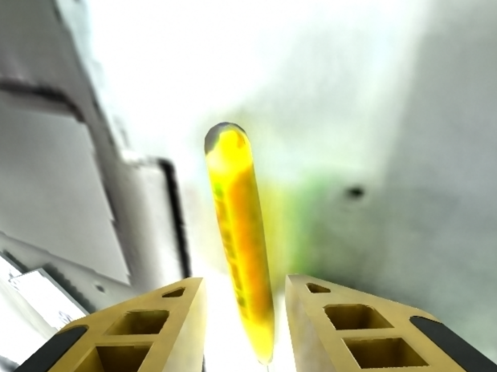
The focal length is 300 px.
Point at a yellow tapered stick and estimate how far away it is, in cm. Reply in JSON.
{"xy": [249, 252], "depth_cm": 7.6}
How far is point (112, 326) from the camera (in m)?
0.063
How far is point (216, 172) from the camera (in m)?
0.065
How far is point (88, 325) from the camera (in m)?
0.063
